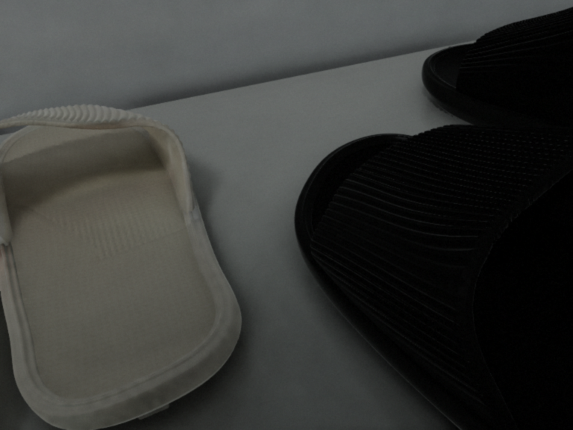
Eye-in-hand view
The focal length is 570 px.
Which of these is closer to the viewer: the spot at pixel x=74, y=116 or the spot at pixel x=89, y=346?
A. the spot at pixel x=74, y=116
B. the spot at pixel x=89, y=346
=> B. the spot at pixel x=89, y=346
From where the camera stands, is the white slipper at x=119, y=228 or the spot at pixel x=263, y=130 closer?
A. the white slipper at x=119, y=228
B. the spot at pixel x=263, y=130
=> A. the white slipper at x=119, y=228
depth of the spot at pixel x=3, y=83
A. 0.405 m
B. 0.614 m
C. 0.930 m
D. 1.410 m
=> A. 0.405 m
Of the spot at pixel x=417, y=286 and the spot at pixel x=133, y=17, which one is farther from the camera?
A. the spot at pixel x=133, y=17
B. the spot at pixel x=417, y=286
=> A. the spot at pixel x=133, y=17
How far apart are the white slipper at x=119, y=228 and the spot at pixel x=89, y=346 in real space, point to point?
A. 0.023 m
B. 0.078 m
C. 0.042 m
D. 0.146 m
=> B. 0.078 m
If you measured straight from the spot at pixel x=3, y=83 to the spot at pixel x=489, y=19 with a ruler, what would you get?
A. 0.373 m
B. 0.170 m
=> A. 0.373 m
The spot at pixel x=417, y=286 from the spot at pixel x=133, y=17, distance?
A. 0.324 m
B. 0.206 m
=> A. 0.324 m
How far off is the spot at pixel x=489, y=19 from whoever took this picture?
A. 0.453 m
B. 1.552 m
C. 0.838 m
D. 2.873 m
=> A. 0.453 m
